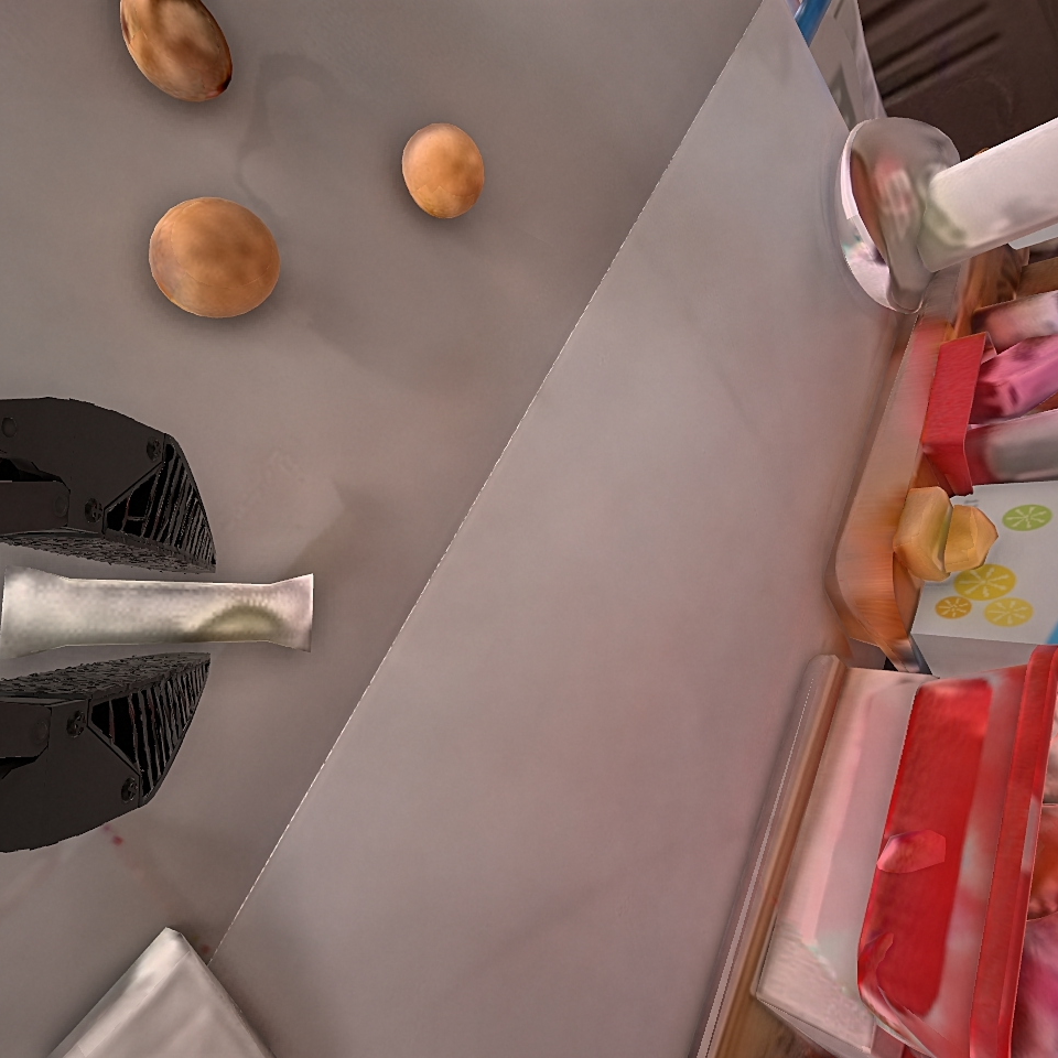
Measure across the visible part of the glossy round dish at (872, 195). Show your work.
Real span ≈ 13.9 cm
Edge pixels: (869, 296), (909, 119)
Span in the image = sqrt((909 - 869)^2 + (296 - 119)^2) = 181 px
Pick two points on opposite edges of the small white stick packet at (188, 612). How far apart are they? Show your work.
Real span ≈ 8.1 cm
Edge pixels: (2, 612), (312, 612)
Span in the image = 312 - 2 = 310 px
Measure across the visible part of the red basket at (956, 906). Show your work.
Real span ≈ 17.2 cm
Edge pixels: (916, 1038), (1020, 664)
Span in the image = sqrt((1020 - 916)^2 + (1038 - 664)^2) = 388 px
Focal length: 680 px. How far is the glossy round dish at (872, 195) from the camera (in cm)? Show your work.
Depth = focal length * real span / span in the image = 680 * 13.9 / 181 = 52.2 cm
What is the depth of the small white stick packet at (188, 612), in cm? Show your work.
Depth = focal length * real span / span in the image = 680 * 8.1 / 310 = 17.8 cm
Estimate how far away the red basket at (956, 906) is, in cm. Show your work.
Depth = focal length * real span / span in the image = 680 * 17.2 / 388 = 30.1 cm
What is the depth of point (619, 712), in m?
0.328
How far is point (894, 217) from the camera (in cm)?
49.6
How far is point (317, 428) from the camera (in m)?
0.247
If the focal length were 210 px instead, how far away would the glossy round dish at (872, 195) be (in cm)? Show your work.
Depth = focal length * real span / span in the image = 210 * 13.9 / 181 = 16.1 cm
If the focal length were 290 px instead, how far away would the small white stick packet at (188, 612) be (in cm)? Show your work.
Depth = focal length * real span / span in the image = 290 * 8.1 / 310 = 7.6 cm
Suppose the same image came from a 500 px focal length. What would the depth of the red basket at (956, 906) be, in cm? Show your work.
Depth = focal length * real span / span in the image = 500 * 17.2 / 388 = 22.2 cm
